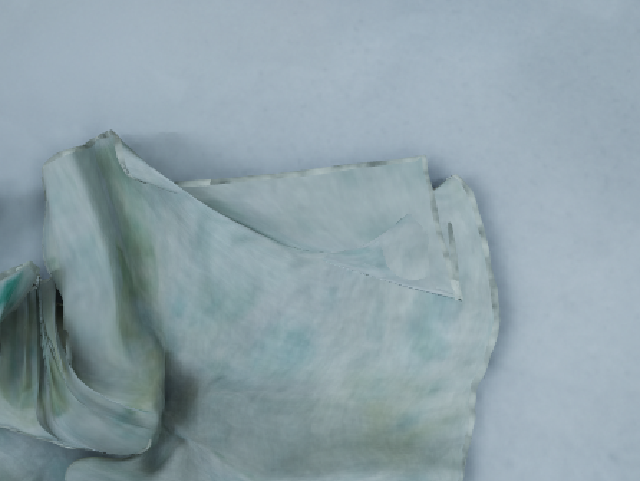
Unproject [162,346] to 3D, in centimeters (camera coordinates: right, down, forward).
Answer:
(-6.2, 4.2, 42.1)

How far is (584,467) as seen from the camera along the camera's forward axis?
15.42 inches

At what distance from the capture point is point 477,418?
1.321ft

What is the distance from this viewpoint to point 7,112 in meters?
0.48

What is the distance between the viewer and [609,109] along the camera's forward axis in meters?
0.47

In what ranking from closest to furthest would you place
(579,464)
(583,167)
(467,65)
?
1. (579,464)
2. (583,167)
3. (467,65)

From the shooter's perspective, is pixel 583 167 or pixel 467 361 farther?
pixel 583 167

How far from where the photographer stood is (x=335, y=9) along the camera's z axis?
1.650ft

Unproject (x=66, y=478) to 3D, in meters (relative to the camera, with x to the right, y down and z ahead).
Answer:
(-0.084, 0.079, 0.359)

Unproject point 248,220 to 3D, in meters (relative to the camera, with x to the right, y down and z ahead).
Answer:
(-0.028, -0.008, 0.418)

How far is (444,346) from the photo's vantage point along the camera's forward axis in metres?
0.41

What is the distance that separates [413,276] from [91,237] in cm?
12.9

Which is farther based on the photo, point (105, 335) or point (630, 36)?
point (630, 36)

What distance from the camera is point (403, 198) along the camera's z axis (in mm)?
437

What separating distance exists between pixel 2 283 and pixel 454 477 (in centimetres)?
18.1

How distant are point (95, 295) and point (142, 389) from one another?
4.9 centimetres

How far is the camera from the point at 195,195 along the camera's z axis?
42.2cm

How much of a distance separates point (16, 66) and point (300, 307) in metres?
0.19

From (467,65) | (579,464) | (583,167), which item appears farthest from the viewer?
(467,65)

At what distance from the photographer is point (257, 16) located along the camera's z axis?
0.50 metres

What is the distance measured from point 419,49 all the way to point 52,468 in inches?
9.64

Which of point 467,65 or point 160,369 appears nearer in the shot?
point 160,369

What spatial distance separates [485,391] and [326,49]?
180 mm
